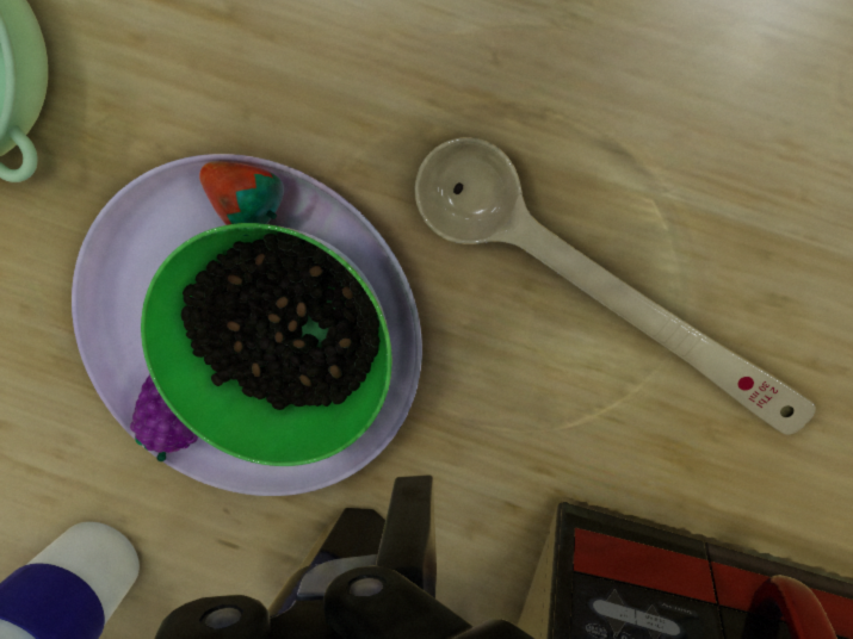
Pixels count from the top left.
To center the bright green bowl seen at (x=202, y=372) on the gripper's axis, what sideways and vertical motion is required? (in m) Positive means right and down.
(-0.218, 0.083)

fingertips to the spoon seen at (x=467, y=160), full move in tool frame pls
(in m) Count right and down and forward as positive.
(-0.041, -0.057, 0.345)

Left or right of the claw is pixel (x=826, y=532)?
right

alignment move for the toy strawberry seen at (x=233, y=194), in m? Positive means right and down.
(-0.182, -0.038)

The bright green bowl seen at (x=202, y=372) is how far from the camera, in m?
0.533

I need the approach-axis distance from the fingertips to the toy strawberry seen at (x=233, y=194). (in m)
0.322

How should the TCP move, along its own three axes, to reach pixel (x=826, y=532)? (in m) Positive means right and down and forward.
(0.204, 0.192, 0.349)

